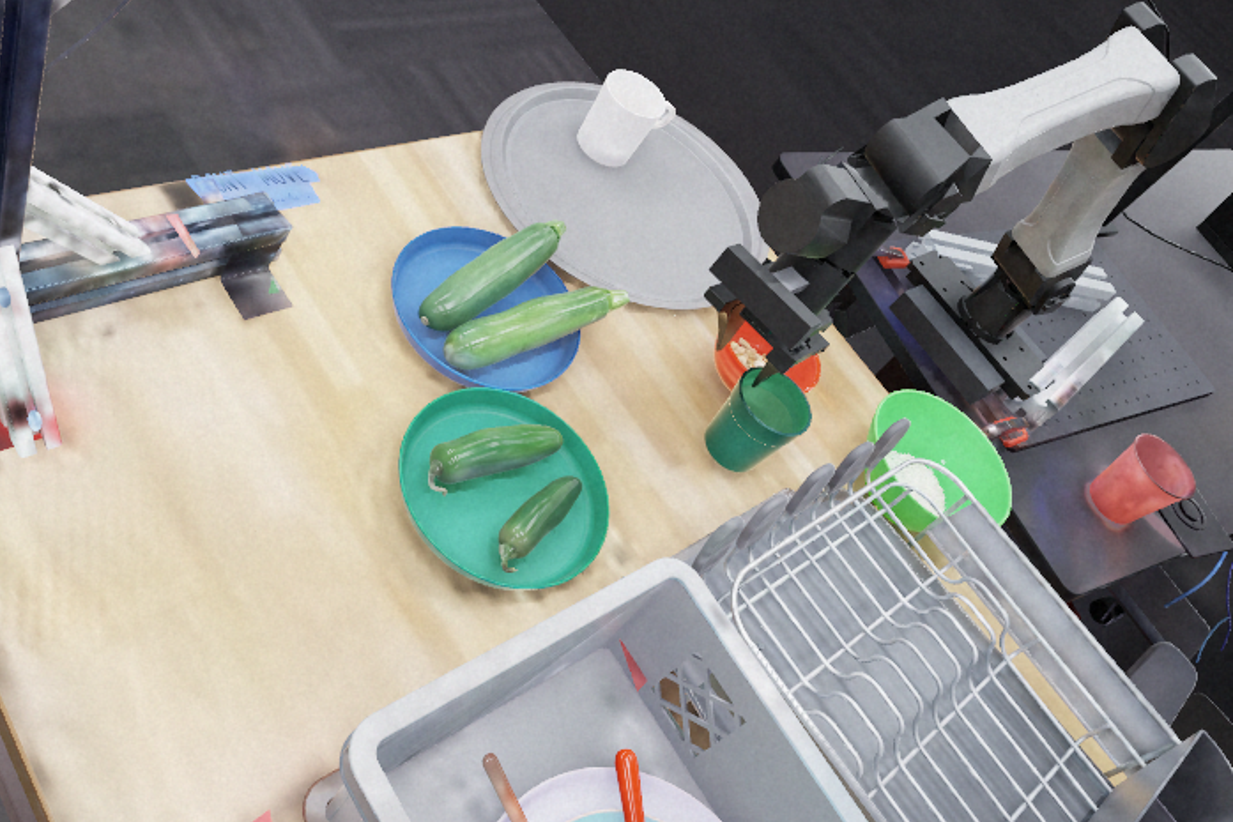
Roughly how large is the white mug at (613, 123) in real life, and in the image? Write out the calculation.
Real size ≈ 10.6 cm
Endpoints: (585, 152), (653, 84)
Size in pixels = sqrt((653 - 585)^2 + (152 - 84)^2) = 96 px
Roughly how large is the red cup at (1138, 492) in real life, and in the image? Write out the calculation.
Real size ≈ 10.3 cm
Endpoints: (1111, 520), (1178, 453)
Size in pixels = sqrt((1178 - 1111)^2 + (520 - 453)^2) = 95 px
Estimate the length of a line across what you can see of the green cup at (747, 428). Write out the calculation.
Real size ≈ 10.4 cm
Endpoints: (715, 461), (795, 381)
Size in pixels = sqrt((795 - 715)^2 + (461 - 381)^2) = 113 px
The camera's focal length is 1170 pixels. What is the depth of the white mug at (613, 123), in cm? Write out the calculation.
Distance = focal length * real size / size in pixels = 1170 * 10.6 / 96 = 129.2 cm
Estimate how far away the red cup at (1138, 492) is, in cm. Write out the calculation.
Distance = focal length * real size / size in pixels = 1170 * 10.3 / 95 = 126.9 cm
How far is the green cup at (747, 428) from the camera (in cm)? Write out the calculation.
Distance = focal length * real size / size in pixels = 1170 * 10.4 / 113 = 107.7 cm
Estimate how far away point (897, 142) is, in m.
0.897
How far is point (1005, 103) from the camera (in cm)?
90.6
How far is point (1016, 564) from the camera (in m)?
1.017
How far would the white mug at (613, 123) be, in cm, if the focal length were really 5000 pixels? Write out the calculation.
Distance = focal length * real size / size in pixels = 5000 * 10.6 / 96 = 552.1 cm
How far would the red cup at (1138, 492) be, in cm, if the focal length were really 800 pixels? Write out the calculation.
Distance = focal length * real size / size in pixels = 800 * 10.3 / 95 = 86.7 cm
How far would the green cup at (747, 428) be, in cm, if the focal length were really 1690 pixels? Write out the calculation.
Distance = focal length * real size / size in pixels = 1690 * 10.4 / 113 = 155.5 cm
